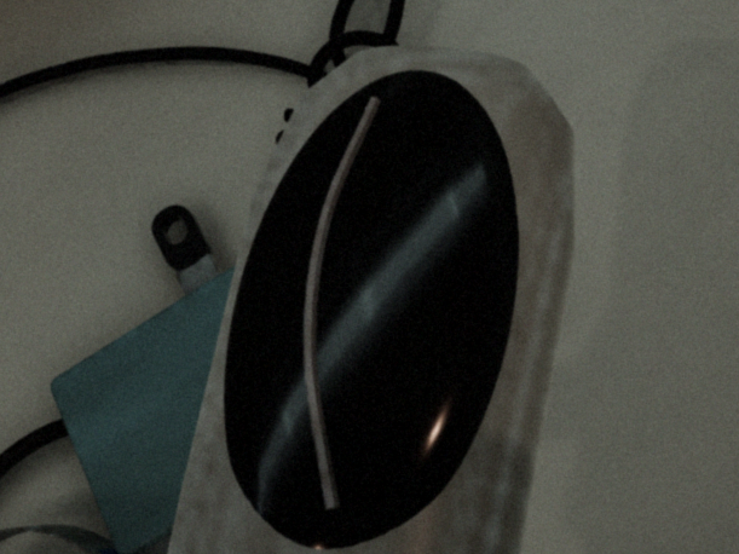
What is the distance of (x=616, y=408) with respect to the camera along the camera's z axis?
0.25m

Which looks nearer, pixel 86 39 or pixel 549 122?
pixel 549 122

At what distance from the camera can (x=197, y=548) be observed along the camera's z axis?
0.325 ft

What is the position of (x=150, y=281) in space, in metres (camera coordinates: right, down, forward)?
(-0.066, 0.001, 0.293)

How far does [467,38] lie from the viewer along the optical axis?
0.30 metres

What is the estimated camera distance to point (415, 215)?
0.338ft

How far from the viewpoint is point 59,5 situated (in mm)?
341

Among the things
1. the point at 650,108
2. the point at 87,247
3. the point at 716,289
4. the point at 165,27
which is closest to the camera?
the point at 716,289

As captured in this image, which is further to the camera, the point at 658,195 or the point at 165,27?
the point at 165,27

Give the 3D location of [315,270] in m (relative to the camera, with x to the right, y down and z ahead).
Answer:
(-0.006, -0.001, 0.102)

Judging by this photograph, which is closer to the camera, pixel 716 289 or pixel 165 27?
pixel 716 289

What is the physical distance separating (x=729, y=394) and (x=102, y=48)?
230 mm

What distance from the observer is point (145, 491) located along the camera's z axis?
0.25 metres

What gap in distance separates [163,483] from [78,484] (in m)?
0.04

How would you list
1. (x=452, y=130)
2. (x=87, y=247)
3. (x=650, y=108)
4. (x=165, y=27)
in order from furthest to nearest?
(x=165, y=27) → (x=87, y=247) → (x=650, y=108) → (x=452, y=130)

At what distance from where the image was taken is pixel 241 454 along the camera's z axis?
0.10 meters

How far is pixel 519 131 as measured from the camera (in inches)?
4.28

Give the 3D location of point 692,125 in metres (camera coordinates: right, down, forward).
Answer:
(0.091, -0.043, 0.269)

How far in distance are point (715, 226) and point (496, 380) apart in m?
0.18

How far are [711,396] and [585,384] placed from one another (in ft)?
0.10

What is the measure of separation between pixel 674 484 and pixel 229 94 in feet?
0.59

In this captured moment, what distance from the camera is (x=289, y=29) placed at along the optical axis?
31.3 cm

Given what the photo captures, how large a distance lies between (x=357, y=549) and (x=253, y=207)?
0.140 feet
